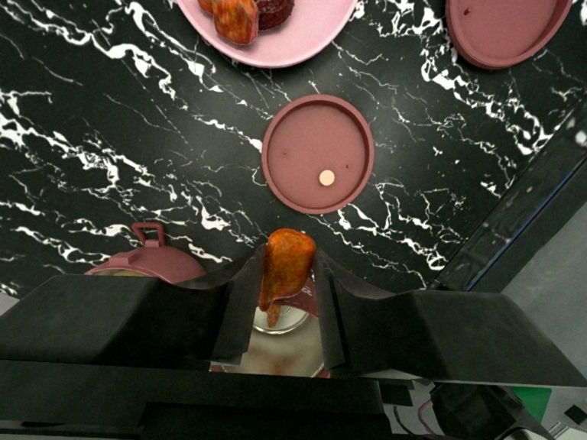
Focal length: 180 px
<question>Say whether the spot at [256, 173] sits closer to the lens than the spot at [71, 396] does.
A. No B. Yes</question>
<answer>A</answer>
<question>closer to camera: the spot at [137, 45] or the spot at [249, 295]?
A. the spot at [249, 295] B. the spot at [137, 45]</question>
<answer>A</answer>
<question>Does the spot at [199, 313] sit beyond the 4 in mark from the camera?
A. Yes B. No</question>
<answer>B</answer>
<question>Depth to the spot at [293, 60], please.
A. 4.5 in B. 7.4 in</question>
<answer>B</answer>
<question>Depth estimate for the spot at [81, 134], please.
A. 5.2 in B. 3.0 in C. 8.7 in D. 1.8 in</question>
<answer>C</answer>
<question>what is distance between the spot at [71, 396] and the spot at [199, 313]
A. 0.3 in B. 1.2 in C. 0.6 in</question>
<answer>B</answer>
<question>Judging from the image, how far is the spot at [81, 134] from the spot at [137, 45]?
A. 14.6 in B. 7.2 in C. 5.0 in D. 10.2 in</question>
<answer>C</answer>
